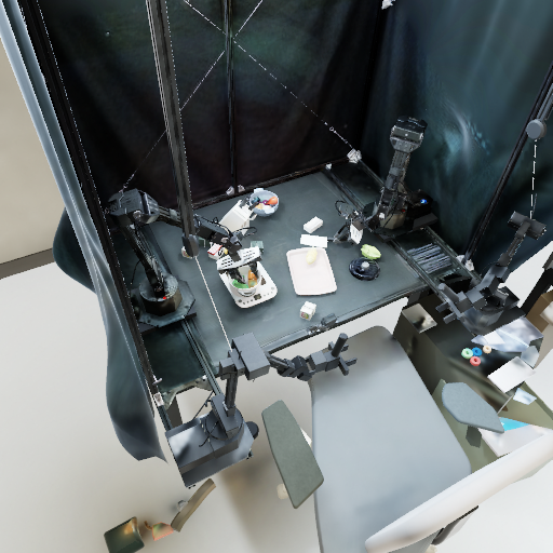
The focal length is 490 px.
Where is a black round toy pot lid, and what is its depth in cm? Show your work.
Location: (369, 269)
Endpoints: (349, 268), (379, 268)
Apparent size = 379 - 349 = 30 px
Real size ~ 11.4 cm
Depth = focal length * real size / apparent size = 490 * 11.4 / 30 = 186.2 cm
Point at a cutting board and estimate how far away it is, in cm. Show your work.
Location: (307, 278)
Endpoints: (291, 275), (330, 266)
Apparent size = sqrt((330 - 291)**2 + (275 - 266)**2) = 40 px
Real size ~ 15.3 cm
Depth = focal length * real size / apparent size = 490 * 15.3 / 40 = 187.4 cm
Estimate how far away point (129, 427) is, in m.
1.215
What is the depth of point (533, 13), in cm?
130.1
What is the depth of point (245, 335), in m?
1.139
